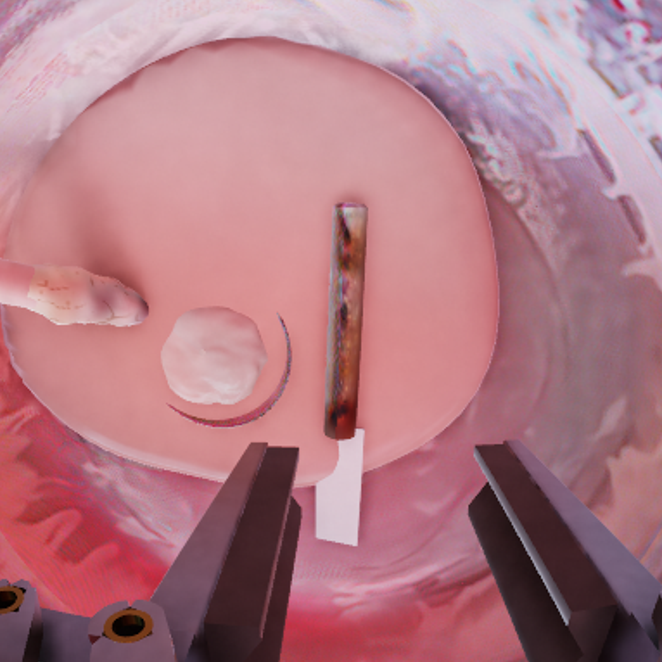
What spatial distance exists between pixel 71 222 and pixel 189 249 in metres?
0.078

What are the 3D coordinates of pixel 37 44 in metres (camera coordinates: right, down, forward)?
(-0.138, -0.136, 0.185)

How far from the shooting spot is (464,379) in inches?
11.33

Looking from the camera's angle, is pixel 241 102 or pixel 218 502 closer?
pixel 218 502

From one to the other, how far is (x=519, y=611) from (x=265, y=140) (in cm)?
24.1

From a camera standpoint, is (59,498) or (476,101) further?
(59,498)

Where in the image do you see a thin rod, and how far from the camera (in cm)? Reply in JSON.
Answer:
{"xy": [343, 339], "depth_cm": 27.6}

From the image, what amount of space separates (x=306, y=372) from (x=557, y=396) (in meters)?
0.155

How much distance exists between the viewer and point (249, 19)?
0.737 ft

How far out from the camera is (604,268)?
261 mm

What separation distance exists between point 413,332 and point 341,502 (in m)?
0.124

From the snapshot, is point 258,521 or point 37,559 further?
point 37,559

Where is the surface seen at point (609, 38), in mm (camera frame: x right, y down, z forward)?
(102, -110, 148)

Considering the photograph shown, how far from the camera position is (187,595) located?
6.1 cm

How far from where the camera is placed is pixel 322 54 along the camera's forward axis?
242mm

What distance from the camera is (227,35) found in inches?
9.34

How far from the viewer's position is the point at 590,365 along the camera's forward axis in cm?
28.4

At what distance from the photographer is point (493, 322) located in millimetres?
281
